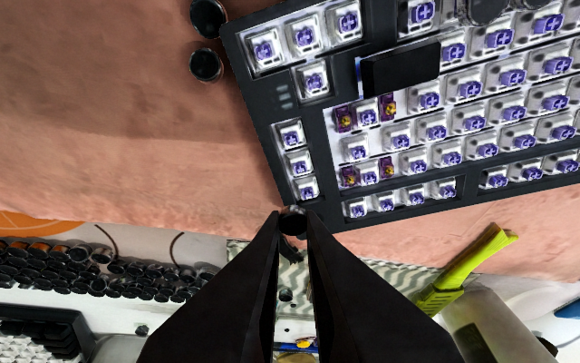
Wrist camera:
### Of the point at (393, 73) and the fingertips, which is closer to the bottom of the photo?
the fingertips

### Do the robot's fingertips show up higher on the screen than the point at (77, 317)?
yes

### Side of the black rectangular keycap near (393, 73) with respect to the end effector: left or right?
right

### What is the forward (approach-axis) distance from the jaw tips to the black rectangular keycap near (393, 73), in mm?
18

